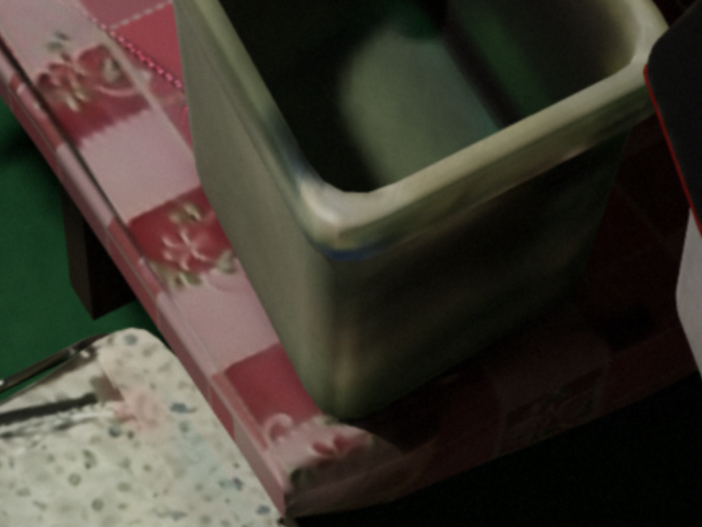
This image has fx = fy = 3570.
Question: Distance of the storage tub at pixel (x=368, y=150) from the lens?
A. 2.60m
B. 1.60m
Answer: A

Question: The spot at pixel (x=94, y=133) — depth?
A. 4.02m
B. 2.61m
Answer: B

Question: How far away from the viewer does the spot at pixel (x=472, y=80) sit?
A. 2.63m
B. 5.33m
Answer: A

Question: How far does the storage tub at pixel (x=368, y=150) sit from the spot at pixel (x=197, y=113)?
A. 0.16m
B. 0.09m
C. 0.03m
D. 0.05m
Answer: A

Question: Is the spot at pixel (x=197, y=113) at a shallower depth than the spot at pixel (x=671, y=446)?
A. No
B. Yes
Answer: B

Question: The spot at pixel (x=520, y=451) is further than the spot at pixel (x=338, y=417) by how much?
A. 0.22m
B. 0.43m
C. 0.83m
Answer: C

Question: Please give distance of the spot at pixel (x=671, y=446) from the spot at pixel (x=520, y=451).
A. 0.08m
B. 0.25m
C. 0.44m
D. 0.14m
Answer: D

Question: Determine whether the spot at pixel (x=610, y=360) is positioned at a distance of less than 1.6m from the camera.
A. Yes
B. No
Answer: B

